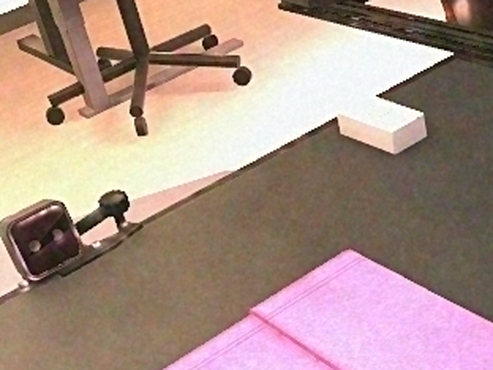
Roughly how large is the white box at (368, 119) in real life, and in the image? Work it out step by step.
Physical span ≈ 7.5 cm
Opposite edges: (339, 109), (423, 138)
Span in pixels = sqrt((423 - 339)^2 + (138 - 109)^2) = 89 px
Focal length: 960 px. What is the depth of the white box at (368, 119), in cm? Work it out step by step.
Distance from the camera = focal length * physical span / span in pixels = 960 * 7.5 / 89 = 80.9 cm
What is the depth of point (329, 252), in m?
0.65
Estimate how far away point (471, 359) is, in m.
0.52
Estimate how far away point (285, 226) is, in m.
0.69
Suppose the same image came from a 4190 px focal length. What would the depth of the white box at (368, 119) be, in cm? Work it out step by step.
Distance from the camera = focal length * physical span / span in pixels = 4190 * 7.5 / 89 = 353.1 cm
